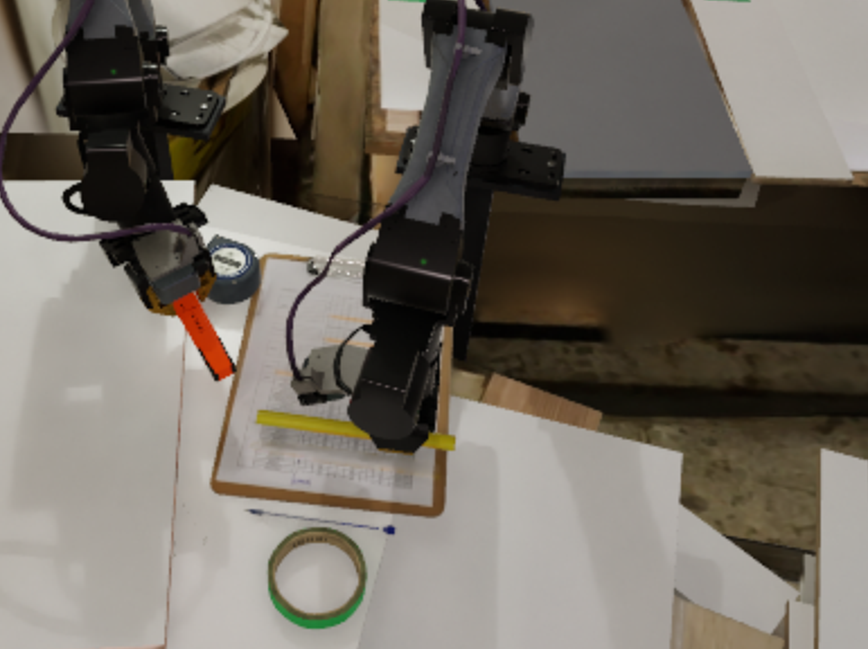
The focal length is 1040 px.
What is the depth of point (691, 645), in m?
1.123
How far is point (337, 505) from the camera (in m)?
1.000
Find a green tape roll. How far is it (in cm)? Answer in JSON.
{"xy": [298, 541], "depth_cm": 96.3}
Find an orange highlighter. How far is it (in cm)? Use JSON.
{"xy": [206, 334], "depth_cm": 104.5}
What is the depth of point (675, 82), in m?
1.899
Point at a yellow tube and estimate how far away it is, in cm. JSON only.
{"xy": [280, 418], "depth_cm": 104.2}
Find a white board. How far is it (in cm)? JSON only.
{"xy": [16, 530], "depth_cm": 94.7}
